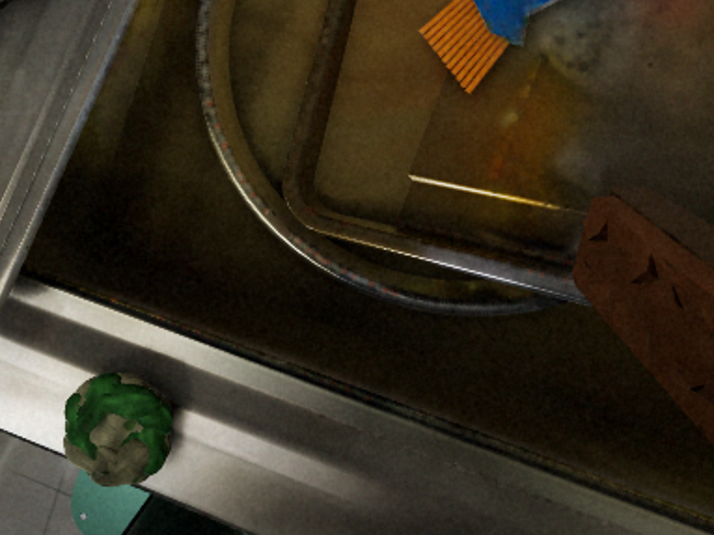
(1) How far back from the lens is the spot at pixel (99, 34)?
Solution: 20.5cm
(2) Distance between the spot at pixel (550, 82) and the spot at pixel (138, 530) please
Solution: 58.9cm
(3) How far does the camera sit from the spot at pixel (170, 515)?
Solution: 60.8cm
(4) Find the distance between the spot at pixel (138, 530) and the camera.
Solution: 58.7cm
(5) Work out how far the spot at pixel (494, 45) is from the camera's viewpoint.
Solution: 34.5cm
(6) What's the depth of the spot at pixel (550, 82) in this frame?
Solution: 34.4cm
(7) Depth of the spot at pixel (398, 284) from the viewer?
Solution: 35.0cm
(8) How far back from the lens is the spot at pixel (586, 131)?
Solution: 33.9cm
